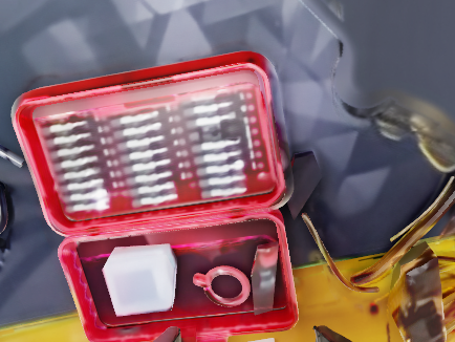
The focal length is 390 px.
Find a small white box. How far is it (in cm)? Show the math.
Position in the image: (149, 277)
Edges: (106, 283), (176, 275)
Size in the image = sqrt((176 - 106)**2 + (283 - 275)**2) = 70 px
Real size ~ 5.2 cm
Depth = focal length * real size / size in the image = 390 * 5.2 / 70 = 29.0 cm
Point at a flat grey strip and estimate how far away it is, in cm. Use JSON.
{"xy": [267, 260], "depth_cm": 28.0}
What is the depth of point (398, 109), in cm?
25.5
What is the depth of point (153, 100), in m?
0.25
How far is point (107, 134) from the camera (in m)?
0.26
